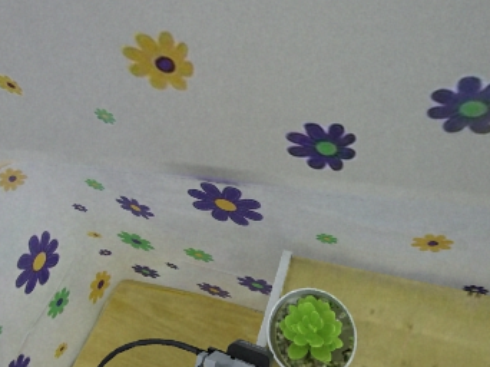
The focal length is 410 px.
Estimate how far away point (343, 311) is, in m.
0.450
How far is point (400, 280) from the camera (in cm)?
53.5
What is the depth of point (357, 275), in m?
0.547
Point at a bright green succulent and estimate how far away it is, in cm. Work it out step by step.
Pixel: (300, 343)
Edges: (280, 366), (342, 304)
Size in the image = √((342 - 280)² + (366 - 304)²) = 88 px
Physical size ≈ 9.2 cm
Distance = focal length · physical size / size in the image = 410 · 9.2 / 88 = 42.9 cm
